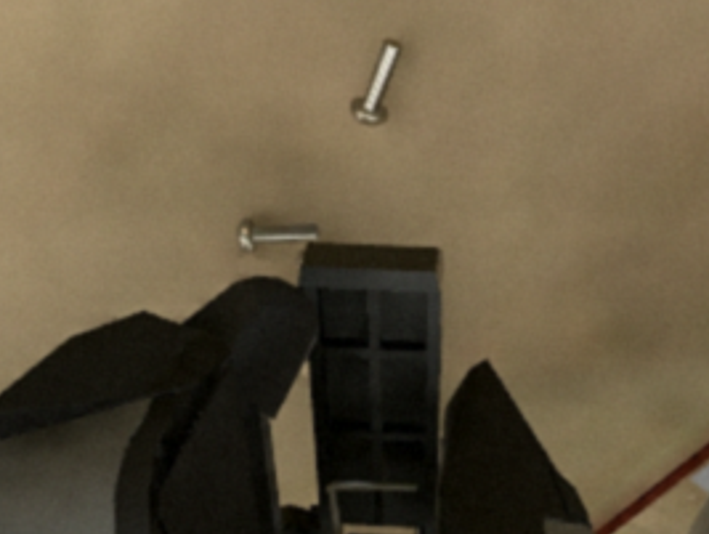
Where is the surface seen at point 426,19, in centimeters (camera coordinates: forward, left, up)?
(13.5, -0.9, 2.9)

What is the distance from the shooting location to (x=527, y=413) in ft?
0.539

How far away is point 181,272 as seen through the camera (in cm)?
16.1

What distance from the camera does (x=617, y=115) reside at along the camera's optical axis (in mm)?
137

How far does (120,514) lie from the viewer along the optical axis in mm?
83

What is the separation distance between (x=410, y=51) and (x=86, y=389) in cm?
6.7

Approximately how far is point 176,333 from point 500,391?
0.041m

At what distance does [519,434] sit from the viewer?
115 millimetres

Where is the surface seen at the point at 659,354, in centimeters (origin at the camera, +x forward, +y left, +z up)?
(15.4, -4.4, -1.3)

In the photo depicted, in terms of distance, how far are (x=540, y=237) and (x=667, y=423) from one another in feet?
0.123

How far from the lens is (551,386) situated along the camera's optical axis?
16.1 centimetres

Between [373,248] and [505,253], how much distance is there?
38 mm

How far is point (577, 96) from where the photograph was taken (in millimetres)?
137

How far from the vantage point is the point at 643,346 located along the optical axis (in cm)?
15.4

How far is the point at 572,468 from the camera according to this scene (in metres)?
0.169

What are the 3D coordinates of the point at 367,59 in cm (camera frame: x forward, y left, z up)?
(13.9, -0.2, 2.5)
